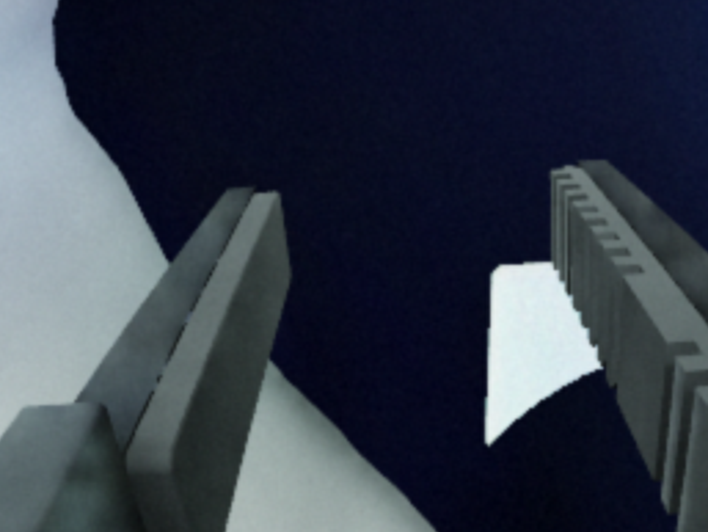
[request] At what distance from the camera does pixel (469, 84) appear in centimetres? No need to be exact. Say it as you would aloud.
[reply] Seventeen centimetres.
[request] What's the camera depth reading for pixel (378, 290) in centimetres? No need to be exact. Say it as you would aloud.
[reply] Sixteen centimetres.
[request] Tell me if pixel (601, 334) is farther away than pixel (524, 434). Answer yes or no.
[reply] No.
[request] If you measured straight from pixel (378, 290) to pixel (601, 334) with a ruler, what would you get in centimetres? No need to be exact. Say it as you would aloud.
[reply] Nine centimetres.
